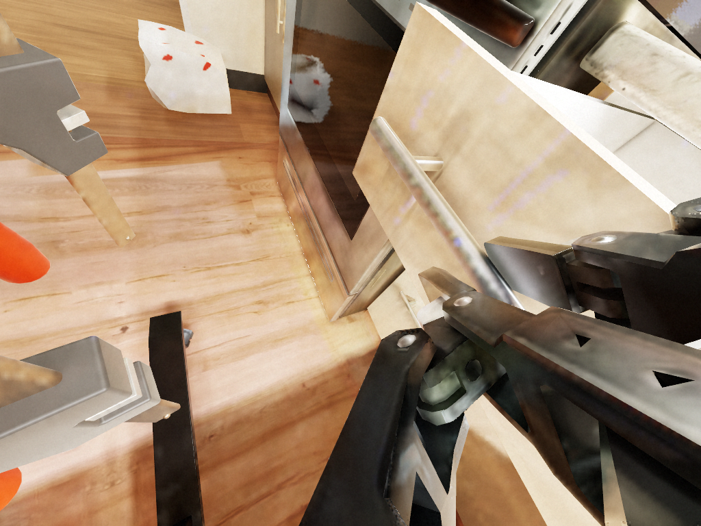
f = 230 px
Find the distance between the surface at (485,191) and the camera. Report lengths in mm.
As far as I can tell, the surface at (485,191) is 127 mm from the camera.
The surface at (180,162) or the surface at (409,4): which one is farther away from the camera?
Of the surface at (180,162) and the surface at (409,4), the one with the larger depth is the surface at (180,162).
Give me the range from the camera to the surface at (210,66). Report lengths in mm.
In camera coordinates, the surface at (210,66) has a depth of 1122 mm.
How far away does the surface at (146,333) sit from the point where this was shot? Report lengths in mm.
The distance between the lens and the surface at (146,333) is 688 mm.
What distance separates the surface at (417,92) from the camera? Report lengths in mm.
From the lens, the surface at (417,92) is about 154 mm away.
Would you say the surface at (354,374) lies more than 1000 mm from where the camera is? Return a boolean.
false
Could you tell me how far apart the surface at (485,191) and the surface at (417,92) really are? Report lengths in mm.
The distance of the surface at (485,191) from the surface at (417,92) is about 83 mm.
